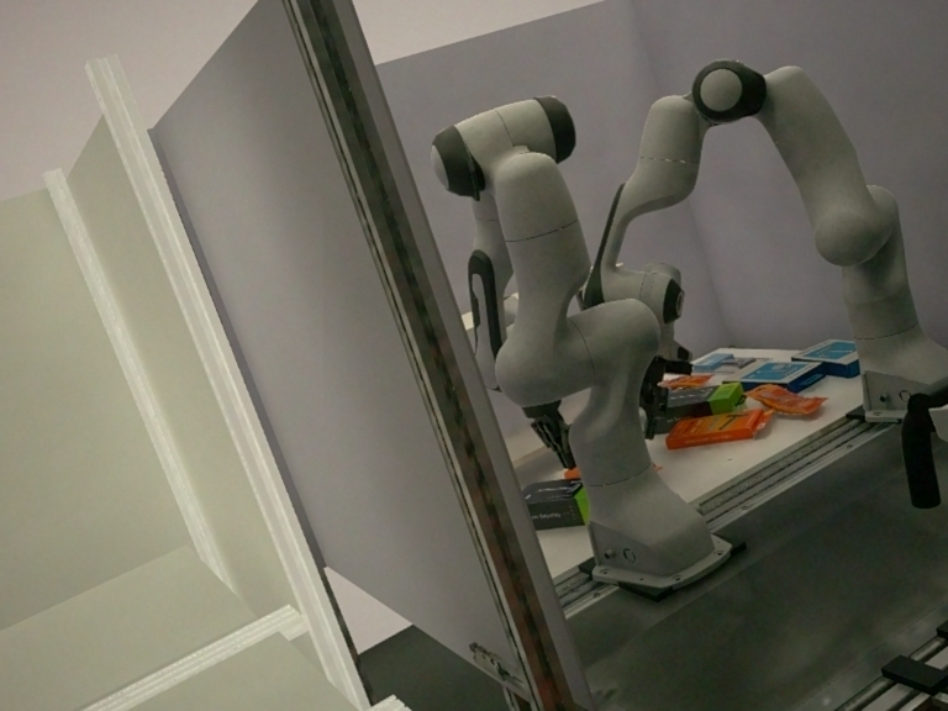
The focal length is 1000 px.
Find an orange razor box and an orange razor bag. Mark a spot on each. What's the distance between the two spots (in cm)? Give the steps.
Orange razor box: at (741, 425), depth ≈ 189.7 cm
Orange razor bag: at (781, 403), depth ≈ 195.4 cm
Offset across the image ≈ 10.3 cm
Depth offset = 195.4 - 189.7 = 5.7 cm
Straight-line distance = √(offset across the image² + depth offset²) = √(10.3² + 5.7²) = 11.8 cm
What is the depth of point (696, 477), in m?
1.788
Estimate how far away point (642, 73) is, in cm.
249.7
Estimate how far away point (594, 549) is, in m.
1.516
